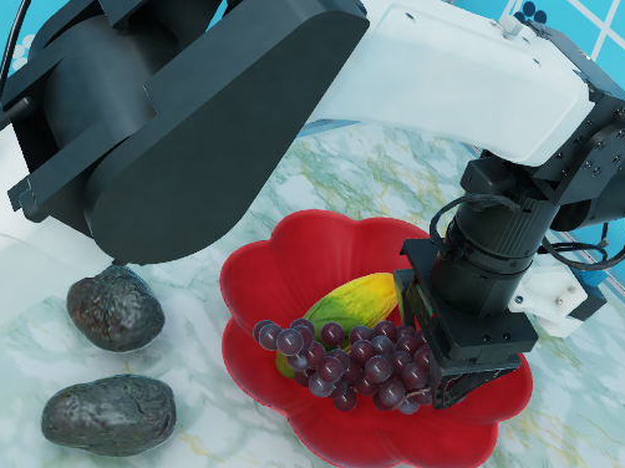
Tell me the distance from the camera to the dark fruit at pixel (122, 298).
about 22.9 in

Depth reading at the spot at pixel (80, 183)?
about 11.1 in

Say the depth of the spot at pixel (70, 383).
about 23.1 in

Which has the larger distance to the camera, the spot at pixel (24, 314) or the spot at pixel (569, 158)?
the spot at pixel (24, 314)

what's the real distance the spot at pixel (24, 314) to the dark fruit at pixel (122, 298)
about 3.5 in

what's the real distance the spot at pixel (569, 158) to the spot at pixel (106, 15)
about 10.0 in

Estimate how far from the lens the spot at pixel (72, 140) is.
about 11.5 in

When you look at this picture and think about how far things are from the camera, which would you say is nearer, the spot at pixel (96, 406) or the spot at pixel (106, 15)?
the spot at pixel (106, 15)

